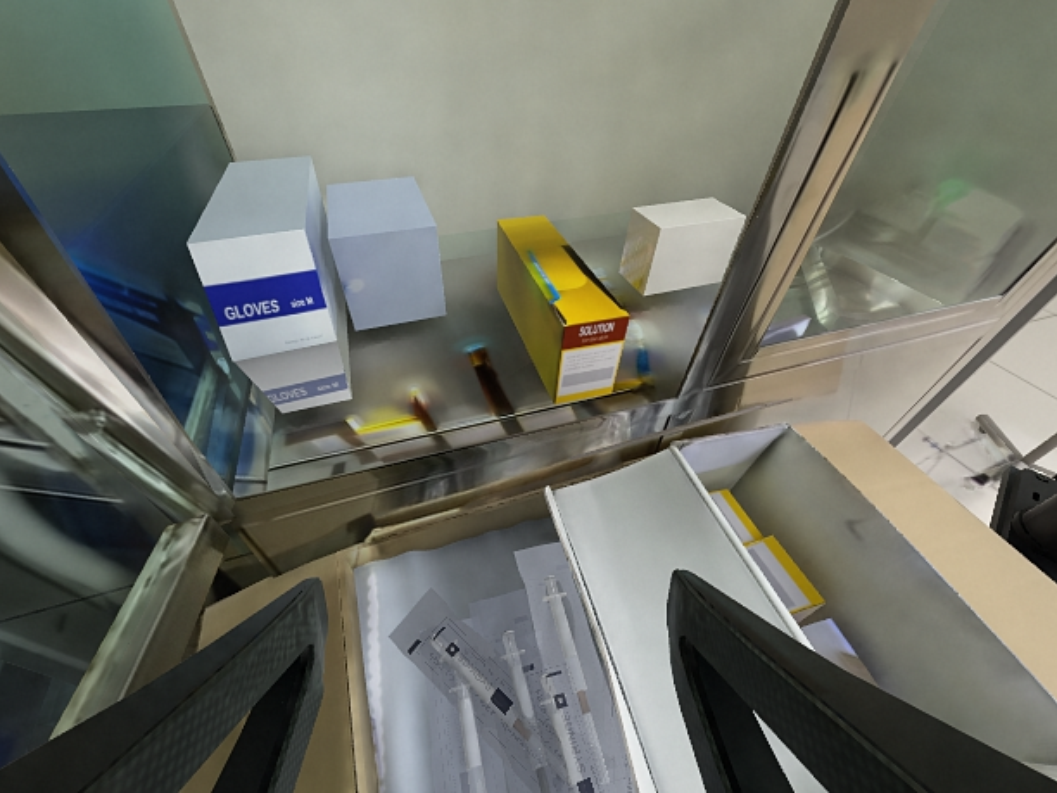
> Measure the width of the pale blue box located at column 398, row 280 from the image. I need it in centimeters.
about 9.9 cm
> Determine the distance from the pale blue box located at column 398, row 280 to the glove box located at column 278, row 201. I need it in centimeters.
about 12.0 cm
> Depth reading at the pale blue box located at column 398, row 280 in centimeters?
about 42.8 cm
